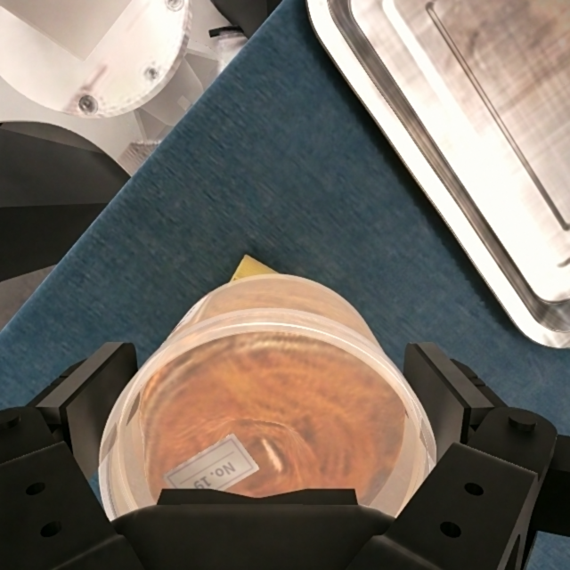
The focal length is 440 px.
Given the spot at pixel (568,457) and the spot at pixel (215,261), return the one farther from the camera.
the spot at pixel (215,261)
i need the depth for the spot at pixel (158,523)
64 mm
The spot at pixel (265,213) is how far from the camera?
244 mm
